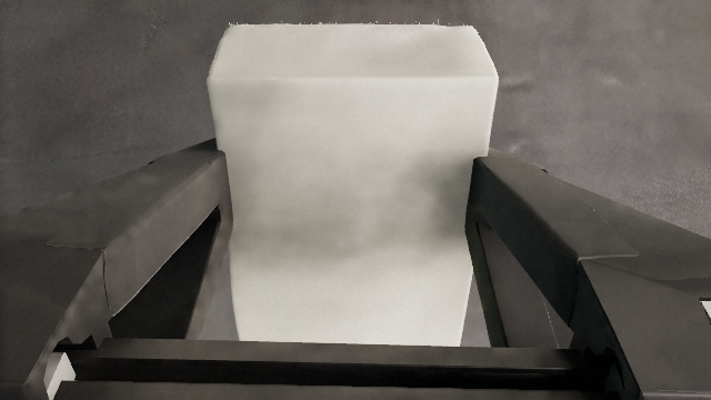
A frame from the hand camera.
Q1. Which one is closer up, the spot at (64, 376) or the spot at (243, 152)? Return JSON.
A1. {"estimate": "spot at (64, 376)"}

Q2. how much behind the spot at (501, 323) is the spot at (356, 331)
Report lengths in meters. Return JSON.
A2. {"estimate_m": 0.05}

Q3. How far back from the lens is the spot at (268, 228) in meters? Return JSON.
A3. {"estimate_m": 0.15}

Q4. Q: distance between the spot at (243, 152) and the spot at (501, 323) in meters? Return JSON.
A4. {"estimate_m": 0.06}

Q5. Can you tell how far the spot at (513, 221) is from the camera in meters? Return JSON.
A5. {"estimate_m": 0.11}

